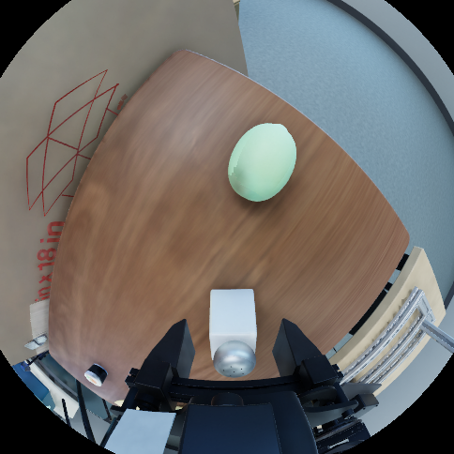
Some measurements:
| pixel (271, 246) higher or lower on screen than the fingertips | higher |
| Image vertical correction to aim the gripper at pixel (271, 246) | up |
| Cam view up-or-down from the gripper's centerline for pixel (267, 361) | down |
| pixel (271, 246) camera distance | 0.145 m |
